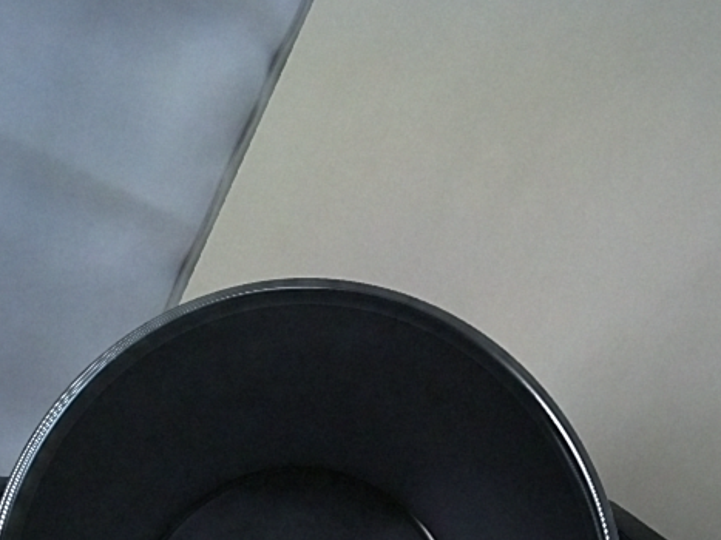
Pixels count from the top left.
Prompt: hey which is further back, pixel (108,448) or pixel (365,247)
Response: Pixel (365,247).

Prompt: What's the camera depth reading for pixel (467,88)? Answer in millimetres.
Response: 333mm.

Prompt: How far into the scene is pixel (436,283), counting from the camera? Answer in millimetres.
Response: 314mm.

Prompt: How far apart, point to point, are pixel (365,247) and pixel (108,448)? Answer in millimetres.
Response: 230mm.

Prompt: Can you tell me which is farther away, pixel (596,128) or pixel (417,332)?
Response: Pixel (596,128).

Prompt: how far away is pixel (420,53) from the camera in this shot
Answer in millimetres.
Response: 356mm.

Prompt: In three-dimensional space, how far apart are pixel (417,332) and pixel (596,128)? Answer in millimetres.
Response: 195mm.

